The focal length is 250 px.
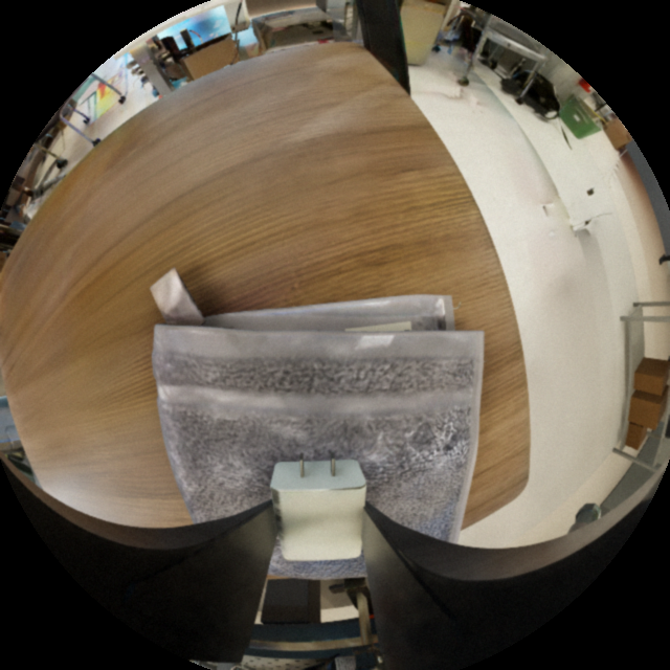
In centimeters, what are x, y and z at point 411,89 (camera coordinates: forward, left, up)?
(78.5, -40.4, 129.0)

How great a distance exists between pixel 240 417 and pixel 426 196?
15.7cm

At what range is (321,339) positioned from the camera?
0.337 ft

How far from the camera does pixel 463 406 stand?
0.112m

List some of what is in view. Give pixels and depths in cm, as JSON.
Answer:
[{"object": "white power adapter", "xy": [309, 494], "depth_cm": 7.9}]

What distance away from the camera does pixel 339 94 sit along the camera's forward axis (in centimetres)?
11.7

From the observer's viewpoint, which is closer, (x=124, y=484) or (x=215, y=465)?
(x=215, y=465)

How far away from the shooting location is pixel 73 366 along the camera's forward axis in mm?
120

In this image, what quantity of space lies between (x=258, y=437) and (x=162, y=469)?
10.0 centimetres

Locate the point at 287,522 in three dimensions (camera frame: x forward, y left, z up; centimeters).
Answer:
(7.8, 1.9, -7.6)

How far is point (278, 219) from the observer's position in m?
0.122

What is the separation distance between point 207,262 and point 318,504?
13.1 centimetres

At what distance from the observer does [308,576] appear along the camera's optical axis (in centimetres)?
10.2

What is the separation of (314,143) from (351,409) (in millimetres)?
153

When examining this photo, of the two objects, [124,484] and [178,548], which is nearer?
[178,548]

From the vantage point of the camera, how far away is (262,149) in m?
0.119

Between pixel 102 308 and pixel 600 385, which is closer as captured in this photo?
pixel 102 308

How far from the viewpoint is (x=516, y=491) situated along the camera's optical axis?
0.137 m
